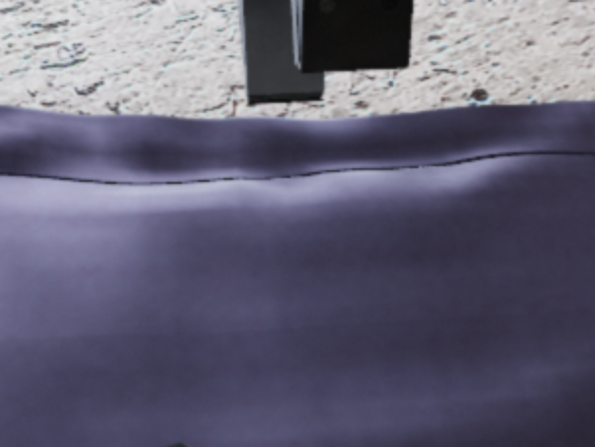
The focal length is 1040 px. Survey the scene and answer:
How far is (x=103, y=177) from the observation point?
0.444 m

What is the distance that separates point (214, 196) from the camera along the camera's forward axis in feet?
1.417

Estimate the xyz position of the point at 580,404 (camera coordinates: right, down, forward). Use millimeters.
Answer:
(100, 64, 378)

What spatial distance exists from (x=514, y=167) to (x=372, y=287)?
3.73 inches

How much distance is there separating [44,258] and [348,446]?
0.141 metres

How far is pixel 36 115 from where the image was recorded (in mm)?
457

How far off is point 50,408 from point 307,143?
0.551 feet

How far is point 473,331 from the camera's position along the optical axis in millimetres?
400

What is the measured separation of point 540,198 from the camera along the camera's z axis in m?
0.448

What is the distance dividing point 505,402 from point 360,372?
0.170 ft

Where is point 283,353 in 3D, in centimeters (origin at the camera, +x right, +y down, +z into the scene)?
(-0.5, 4.8, 38.7)

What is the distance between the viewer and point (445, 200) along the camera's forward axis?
1.445 feet

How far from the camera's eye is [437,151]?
46.6 cm

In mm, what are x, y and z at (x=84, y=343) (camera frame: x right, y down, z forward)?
(-79, 44, 380)

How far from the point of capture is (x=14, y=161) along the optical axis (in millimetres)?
441

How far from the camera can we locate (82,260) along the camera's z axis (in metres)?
0.405
